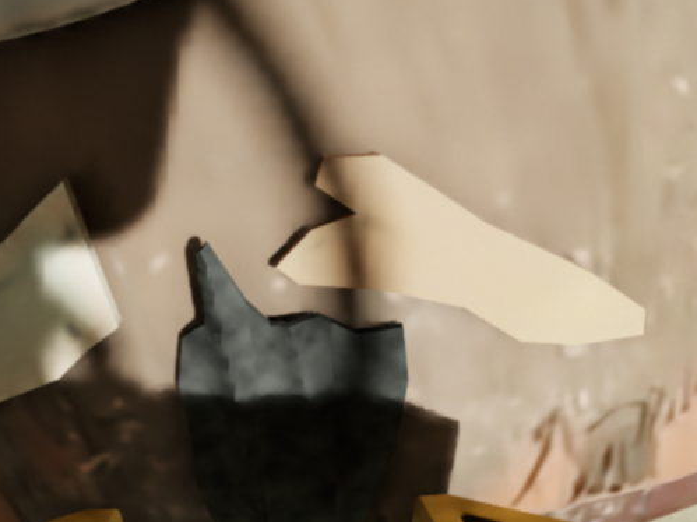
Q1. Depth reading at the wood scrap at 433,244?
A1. Maybe 81 millimetres.

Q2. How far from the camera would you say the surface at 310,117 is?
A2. It's 75 millimetres away.

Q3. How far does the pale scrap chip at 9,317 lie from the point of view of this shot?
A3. About 77 millimetres.

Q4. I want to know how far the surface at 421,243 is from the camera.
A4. I'd estimate 81 millimetres.

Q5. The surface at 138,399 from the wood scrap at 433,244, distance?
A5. It's about 45 millimetres.

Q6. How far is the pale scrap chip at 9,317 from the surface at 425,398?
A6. I get 58 millimetres.

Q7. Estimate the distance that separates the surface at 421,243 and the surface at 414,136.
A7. Roughly 13 millimetres.

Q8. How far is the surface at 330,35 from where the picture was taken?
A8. The surface at 330,35 sits about 72 millimetres away.

